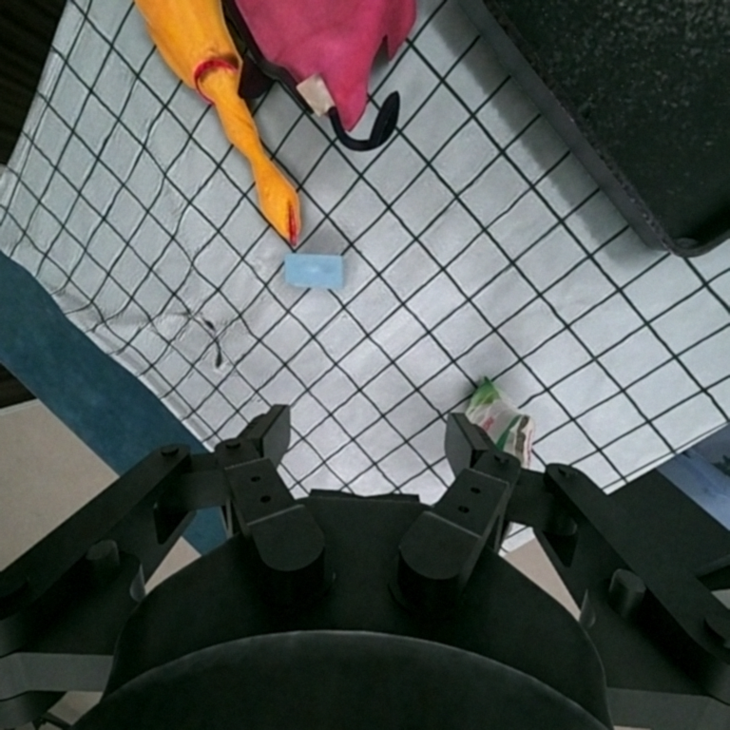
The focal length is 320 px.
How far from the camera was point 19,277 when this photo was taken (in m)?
0.41

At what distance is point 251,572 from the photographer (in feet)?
0.21

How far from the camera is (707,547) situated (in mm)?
318

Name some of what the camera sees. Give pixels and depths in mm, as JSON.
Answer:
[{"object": "pink cloth", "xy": [290, 37], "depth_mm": 244}, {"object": "orange rubber chicken", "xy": [206, 62], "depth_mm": 260}, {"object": "light blue block", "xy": [306, 263], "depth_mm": 265}]

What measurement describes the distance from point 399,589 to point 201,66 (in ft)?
1.25

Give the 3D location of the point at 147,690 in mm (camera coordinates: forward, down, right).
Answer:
(28, 28, -19)

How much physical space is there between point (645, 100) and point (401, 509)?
1.121 feet

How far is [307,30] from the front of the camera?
234 millimetres

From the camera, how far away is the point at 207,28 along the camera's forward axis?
0.26 m

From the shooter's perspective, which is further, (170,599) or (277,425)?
(277,425)

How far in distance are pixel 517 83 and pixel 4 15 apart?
729mm

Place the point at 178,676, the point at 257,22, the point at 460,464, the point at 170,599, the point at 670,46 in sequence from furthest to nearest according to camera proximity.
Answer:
1. the point at 257,22
2. the point at 670,46
3. the point at 460,464
4. the point at 170,599
5. the point at 178,676

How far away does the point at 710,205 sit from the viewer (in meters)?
0.24

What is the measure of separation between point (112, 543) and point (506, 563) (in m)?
0.08

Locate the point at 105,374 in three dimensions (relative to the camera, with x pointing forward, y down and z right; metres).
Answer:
(0.419, 0.012, -0.345)

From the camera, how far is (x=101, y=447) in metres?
0.45

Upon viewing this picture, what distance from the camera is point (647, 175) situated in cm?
24.3

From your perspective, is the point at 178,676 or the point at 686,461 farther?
the point at 686,461
